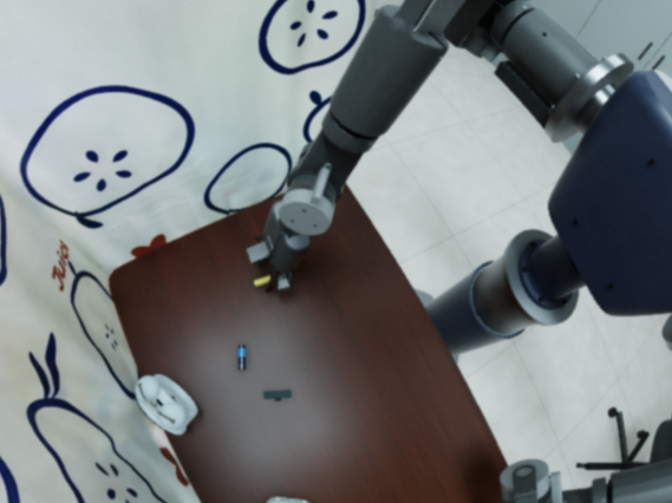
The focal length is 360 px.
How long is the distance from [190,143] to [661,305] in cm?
70.2

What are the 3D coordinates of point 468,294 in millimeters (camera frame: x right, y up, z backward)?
(285, -89, -731)

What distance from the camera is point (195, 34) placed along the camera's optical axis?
356 mm

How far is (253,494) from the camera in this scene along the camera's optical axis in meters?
0.56

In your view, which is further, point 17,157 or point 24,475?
point 17,157

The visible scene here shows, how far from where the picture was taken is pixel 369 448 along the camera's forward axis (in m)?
0.63

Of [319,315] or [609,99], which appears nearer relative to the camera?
[609,99]

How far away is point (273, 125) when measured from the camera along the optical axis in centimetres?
58.9

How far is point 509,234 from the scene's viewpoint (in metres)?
1.77

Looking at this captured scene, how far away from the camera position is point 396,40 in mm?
218

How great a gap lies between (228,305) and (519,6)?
73.7cm

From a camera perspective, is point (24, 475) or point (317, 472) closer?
point (24, 475)

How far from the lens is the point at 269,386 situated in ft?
2.12

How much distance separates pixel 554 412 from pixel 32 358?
6.428 feet

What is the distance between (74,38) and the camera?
0.27m

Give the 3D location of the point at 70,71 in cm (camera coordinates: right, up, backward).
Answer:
(-30.4, 22.1, -30.3)

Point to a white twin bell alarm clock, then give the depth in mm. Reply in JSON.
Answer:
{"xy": [161, 396], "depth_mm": 507}

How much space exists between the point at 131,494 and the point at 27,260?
0.33 m
